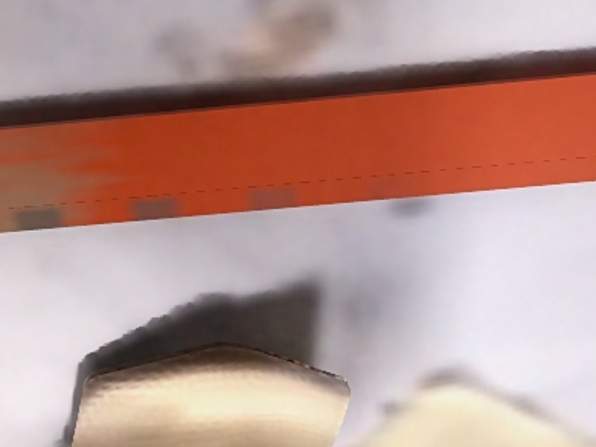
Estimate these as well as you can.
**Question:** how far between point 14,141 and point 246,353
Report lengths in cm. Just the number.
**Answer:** 3.6

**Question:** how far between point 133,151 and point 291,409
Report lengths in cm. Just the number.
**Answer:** 3.9

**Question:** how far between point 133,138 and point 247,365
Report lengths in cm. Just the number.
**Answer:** 3.2

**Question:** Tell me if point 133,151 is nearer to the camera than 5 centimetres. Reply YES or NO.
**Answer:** NO

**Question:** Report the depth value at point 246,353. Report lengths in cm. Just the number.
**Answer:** 11.1

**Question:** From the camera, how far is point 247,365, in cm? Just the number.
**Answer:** 11.2

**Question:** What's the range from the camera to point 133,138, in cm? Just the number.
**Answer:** 9.8

